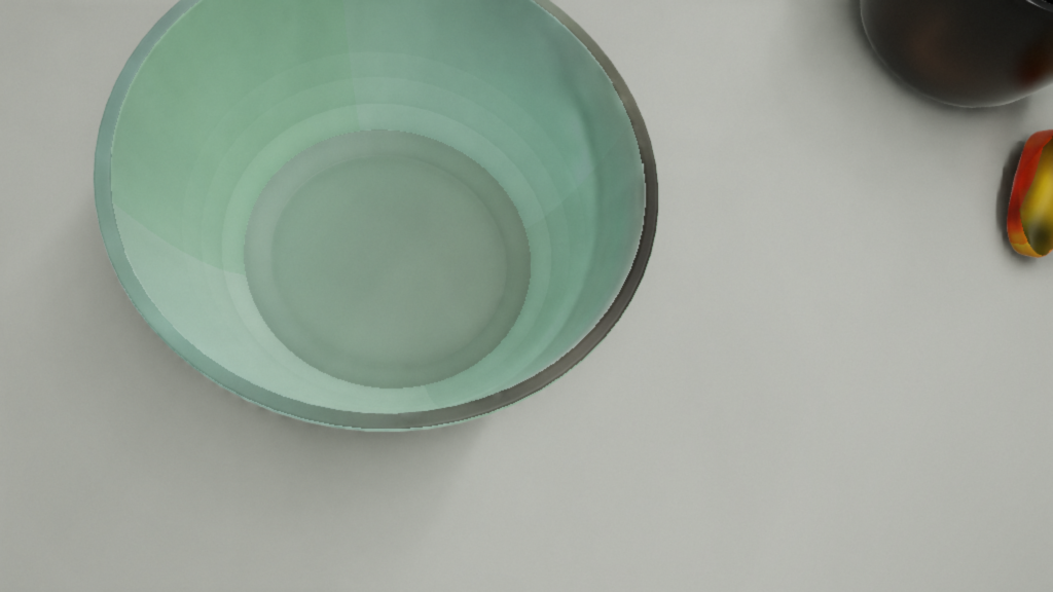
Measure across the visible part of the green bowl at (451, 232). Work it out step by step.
Real size ≈ 15.9 cm
Edge pixels: (96, 215), (657, 215)
Size in the image = 657 - 96 = 561 px
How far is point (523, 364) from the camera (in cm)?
27.6
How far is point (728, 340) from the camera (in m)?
0.33
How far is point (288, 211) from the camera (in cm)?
31.9
